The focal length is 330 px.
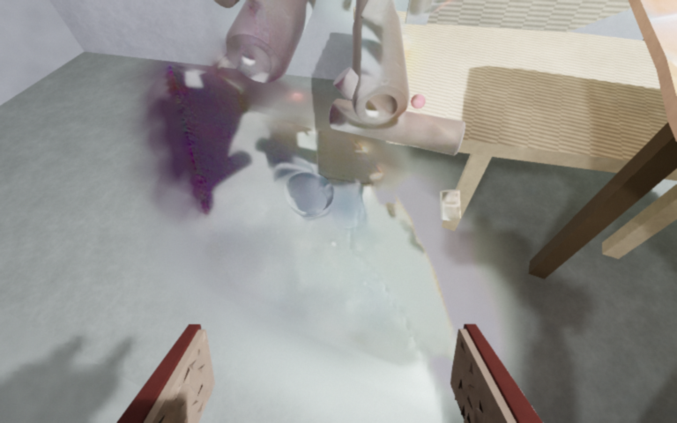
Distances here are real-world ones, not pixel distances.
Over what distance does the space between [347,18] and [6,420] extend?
1.636m

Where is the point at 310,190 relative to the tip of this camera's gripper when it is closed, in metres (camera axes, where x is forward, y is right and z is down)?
(1.077, -0.098, -0.120)

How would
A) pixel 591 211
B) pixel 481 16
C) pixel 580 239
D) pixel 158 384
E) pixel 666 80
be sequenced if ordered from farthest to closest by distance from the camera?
pixel 481 16, pixel 580 239, pixel 591 211, pixel 666 80, pixel 158 384

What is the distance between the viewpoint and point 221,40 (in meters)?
1.545

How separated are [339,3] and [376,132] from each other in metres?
0.843

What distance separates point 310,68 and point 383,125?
3.222 ft

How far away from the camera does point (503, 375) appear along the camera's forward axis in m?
0.081

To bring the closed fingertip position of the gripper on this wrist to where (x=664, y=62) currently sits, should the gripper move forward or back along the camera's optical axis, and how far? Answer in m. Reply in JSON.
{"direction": "forward", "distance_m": 0.296}

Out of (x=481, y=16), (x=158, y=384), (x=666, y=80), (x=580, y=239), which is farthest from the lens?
(x=481, y=16)

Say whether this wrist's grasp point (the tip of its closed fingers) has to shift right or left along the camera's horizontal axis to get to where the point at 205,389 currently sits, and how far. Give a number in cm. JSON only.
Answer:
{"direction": "left", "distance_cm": 3.8}

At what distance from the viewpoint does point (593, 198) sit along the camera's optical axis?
742mm

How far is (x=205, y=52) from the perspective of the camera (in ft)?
5.314

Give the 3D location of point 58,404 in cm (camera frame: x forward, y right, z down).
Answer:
(82.2, -69.8, 48.1)

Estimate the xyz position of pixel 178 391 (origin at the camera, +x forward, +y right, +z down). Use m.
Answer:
(0.081, -0.039, 0.044)

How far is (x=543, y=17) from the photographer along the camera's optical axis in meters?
1.014

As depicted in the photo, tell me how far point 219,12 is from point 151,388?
170.5 centimetres

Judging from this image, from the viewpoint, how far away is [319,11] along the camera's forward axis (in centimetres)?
134.0

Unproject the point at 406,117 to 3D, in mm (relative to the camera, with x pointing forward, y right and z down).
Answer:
(720, 149, -205)

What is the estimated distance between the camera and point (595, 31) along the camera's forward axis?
1.176 meters

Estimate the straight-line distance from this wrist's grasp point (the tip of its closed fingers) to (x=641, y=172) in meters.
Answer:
0.769

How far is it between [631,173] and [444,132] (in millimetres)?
355

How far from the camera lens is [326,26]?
4.537 ft

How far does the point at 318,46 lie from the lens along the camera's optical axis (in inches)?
57.48

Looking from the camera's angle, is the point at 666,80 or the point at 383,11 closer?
the point at 666,80

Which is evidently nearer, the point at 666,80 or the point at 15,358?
the point at 666,80

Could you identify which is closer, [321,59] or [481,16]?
[481,16]

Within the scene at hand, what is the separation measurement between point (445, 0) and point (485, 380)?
121.3 centimetres
